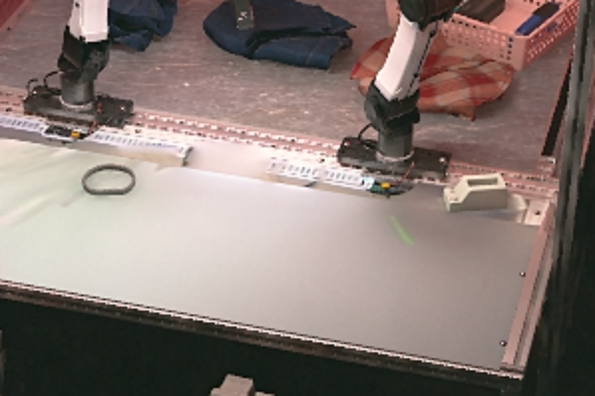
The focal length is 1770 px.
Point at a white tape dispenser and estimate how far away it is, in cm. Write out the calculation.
Location: (478, 188)
Edge pixels: (443, 195), (506, 190)
Size in pixels = √((506 − 443)² + (195 − 190)²) = 63 px
Physical size ≈ 10.9 cm
Distance = focal length × physical size ÷ size in pixels = 1770 × 10.9 ÷ 63 = 306.2 cm
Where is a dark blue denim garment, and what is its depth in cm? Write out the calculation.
Location: (299, 46)
Edge pixels: (202, 20), (353, 41)
Size in pixels = √((353 − 202)² + (41 − 20)²) = 152 px
Physical size ≈ 30.6 cm
Distance = focal length × physical size ÷ size in pixels = 1770 × 30.6 ÷ 152 = 356.3 cm
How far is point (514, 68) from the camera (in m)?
3.410
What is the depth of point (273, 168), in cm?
317.7
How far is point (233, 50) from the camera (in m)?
3.496
